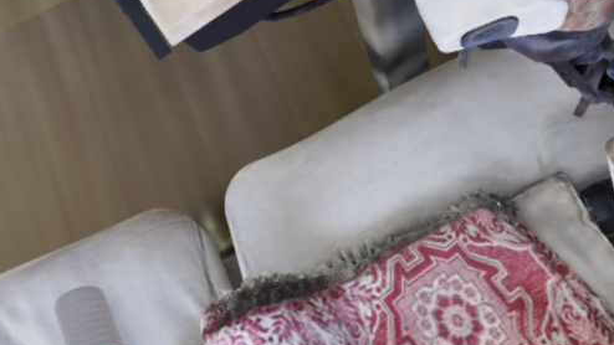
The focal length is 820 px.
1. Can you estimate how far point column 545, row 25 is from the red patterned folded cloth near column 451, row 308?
492 millimetres
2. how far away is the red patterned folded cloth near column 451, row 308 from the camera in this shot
874 millimetres
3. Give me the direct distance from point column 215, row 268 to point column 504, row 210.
430 millimetres
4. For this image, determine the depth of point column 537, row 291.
863 millimetres
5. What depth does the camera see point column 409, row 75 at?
1352 millimetres
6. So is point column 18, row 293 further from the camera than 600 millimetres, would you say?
yes
